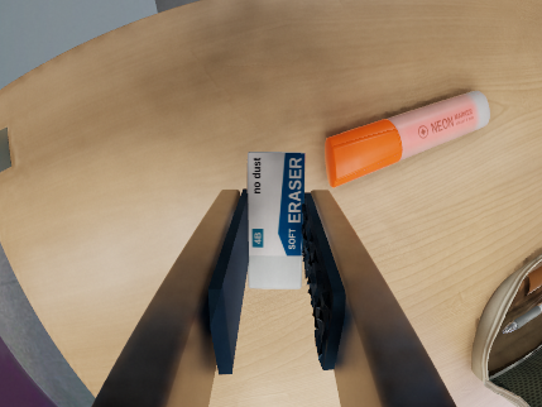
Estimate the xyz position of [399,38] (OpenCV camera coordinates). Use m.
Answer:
(0.074, -0.095, 0.146)

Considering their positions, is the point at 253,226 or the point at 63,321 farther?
the point at 63,321

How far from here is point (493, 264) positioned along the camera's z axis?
7.78 inches

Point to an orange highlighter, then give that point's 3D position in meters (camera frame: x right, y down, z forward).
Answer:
(439, 127), at (0.093, -0.042, 0.147)

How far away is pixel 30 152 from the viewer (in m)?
0.134

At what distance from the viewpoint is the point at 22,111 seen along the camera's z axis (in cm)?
12.8

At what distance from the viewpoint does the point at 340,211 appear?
2.93 inches

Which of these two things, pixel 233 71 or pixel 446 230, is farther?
pixel 446 230

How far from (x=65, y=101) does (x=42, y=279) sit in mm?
111

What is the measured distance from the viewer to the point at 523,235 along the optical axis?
0.647 ft

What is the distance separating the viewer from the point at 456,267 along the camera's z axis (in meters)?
0.191

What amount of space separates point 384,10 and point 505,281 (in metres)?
0.233

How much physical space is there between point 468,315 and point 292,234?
216 millimetres

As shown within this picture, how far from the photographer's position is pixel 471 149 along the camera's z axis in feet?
0.555

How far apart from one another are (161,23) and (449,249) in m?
0.226

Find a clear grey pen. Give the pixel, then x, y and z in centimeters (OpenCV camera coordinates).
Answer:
(536, 310), at (27.1, 11.3, 21.5)

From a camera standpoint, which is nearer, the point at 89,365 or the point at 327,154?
the point at 327,154

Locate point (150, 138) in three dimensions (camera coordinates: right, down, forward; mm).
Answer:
(-61, -33, 144)

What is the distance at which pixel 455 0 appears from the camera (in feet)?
0.468
